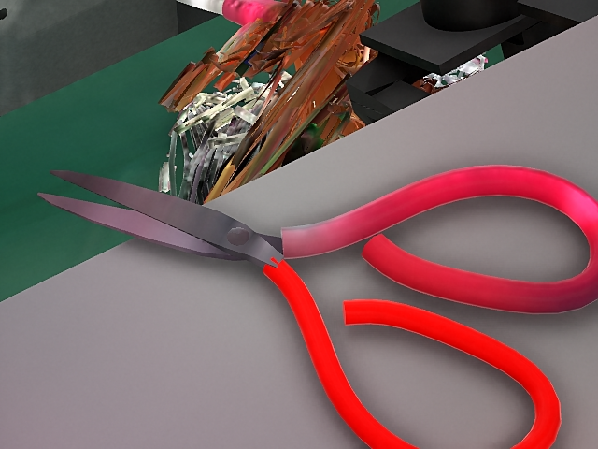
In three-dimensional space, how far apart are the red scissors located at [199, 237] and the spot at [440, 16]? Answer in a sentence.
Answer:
Measured point to point, the red scissors located at [199, 237] and the spot at [440, 16] are 0.425 m apart.
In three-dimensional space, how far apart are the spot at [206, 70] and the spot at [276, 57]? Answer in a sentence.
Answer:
Measured point to point, the spot at [206, 70] and the spot at [276, 57] are 0.046 m apart.
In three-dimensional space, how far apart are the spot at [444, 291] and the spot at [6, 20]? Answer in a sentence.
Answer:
Measured point to point, the spot at [444, 291] and the spot at [6, 20] are 1.295 m apart.
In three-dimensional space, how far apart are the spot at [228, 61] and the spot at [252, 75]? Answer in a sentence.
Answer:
Measured point to point, the spot at [228, 61] and the spot at [252, 75] are 0.038 m apart.
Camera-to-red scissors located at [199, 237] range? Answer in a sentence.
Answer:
The depth of the red scissors located at [199, 237] is 0.466 m.
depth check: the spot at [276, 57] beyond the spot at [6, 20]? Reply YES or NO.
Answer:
NO.
